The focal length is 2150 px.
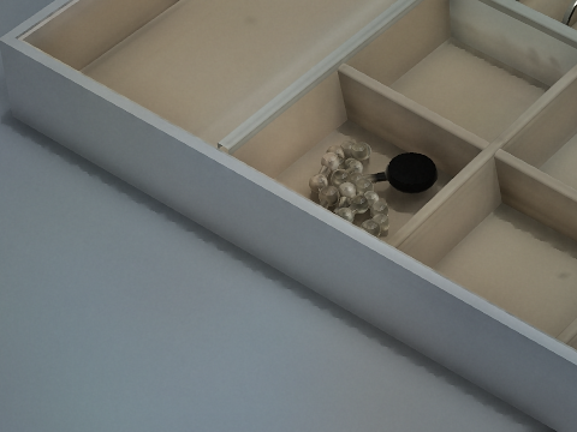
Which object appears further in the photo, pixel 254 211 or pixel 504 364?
pixel 254 211

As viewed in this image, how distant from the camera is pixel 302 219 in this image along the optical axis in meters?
0.476

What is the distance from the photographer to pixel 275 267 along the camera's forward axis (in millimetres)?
496

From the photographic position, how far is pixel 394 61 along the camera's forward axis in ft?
1.741

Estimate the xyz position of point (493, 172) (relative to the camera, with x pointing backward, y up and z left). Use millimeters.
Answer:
(-492, 10, -47)

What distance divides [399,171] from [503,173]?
2.5 centimetres

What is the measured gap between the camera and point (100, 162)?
52.3 cm

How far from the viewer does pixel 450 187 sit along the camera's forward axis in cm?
48.1

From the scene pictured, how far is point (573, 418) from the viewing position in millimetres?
450

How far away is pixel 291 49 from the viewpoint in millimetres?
546

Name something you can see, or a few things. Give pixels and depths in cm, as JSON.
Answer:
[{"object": "beaded accessory", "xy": [350, 183], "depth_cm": 50.0}]

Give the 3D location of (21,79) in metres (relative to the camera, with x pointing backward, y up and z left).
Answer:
(-0.526, 0.033, 0.065)

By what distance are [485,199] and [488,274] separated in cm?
1.9

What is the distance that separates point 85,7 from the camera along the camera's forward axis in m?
0.536

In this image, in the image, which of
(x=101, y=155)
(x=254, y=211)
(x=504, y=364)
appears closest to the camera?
(x=504, y=364)

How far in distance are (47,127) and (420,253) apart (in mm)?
107

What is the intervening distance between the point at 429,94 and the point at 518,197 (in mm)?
48
